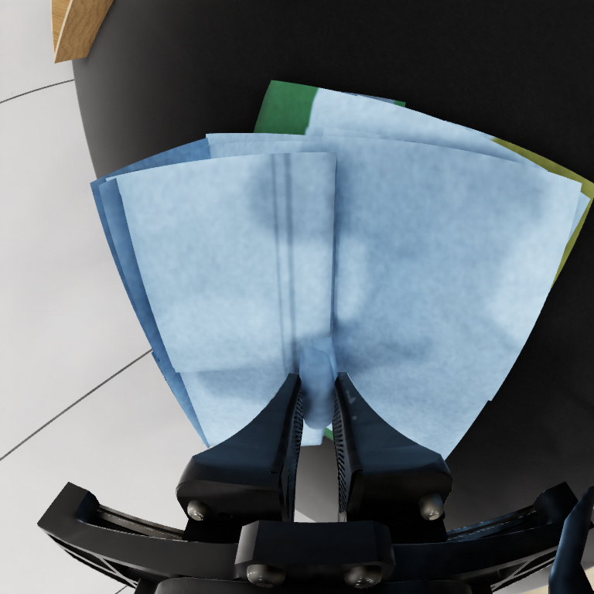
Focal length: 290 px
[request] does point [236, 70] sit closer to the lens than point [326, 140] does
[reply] No
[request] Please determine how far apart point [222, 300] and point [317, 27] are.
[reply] 10.9 centimeters
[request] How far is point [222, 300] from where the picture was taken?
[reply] 9.9 centimeters
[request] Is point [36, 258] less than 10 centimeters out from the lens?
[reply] No
